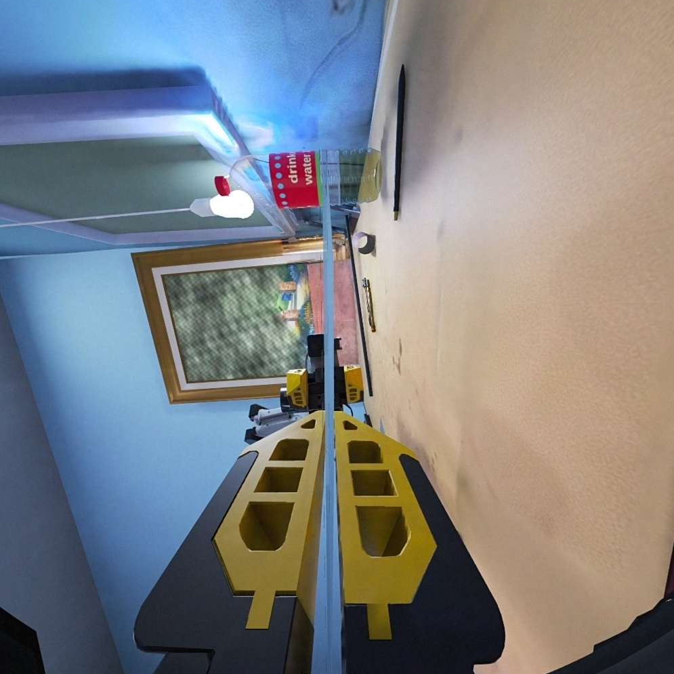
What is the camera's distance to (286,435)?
0.253 feet

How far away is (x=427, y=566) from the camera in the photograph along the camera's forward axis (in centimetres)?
4.1

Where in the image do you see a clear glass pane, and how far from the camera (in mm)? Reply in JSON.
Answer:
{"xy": [324, 208], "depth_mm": 62}

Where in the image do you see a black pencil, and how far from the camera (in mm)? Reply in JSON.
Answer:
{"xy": [402, 95], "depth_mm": 240}

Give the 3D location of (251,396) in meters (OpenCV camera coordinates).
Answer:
(-0.514, 0.351, 1.264)

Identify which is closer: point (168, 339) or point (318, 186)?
point (318, 186)

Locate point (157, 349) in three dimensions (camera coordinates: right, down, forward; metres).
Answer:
(-1.034, 0.067, 1.213)

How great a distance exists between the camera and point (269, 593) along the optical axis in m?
0.036

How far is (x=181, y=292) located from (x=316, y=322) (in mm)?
760

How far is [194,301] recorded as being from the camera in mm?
1185

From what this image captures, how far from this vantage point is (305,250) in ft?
3.635

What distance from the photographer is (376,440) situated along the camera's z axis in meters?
0.075

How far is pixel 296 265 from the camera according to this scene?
113.8 centimetres

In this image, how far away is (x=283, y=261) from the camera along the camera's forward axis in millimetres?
1128

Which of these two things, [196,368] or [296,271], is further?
[196,368]

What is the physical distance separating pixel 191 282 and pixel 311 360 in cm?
112.8

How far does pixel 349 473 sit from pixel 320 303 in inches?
44.03

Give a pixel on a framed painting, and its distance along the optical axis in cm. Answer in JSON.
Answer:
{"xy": [220, 299], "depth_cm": 118.0}

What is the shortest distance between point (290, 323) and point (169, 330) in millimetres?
701

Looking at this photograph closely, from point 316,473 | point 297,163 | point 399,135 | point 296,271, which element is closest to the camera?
point 316,473
